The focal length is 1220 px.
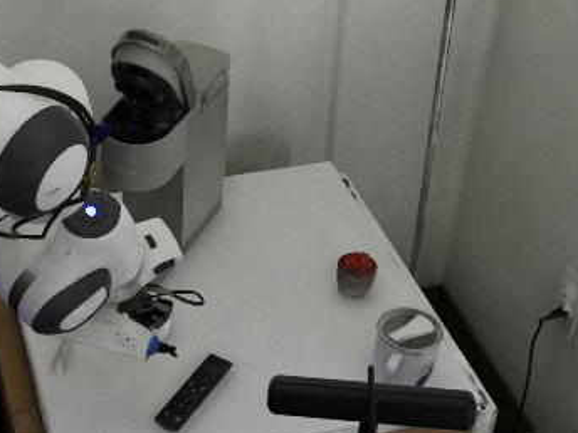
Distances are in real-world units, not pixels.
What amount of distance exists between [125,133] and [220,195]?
0.976 ft

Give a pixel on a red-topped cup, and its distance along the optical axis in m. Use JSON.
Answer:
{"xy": [353, 286], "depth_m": 1.869}

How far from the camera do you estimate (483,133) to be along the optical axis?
2.475m

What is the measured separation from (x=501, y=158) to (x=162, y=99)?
0.904 m

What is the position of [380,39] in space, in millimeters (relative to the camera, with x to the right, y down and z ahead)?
(171, -332, 2305)

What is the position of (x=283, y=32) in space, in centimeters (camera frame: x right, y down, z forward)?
(-1.1, -33.5, 222.7)

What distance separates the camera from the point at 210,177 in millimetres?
1948

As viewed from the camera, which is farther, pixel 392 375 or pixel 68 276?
pixel 392 375

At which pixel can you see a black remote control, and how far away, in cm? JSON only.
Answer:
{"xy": [170, 415], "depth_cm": 166.2}

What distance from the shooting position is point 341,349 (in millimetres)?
1811

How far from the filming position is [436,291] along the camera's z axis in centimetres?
277.9

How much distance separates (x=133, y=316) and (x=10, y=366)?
321mm

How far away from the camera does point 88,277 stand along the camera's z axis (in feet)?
4.586

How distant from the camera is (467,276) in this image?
2638mm

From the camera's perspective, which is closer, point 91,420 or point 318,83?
point 91,420

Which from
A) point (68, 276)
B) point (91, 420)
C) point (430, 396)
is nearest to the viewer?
point (430, 396)

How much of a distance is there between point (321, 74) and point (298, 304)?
0.593m

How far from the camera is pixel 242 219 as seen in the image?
6.682ft

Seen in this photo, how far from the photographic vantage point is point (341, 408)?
3.382 ft
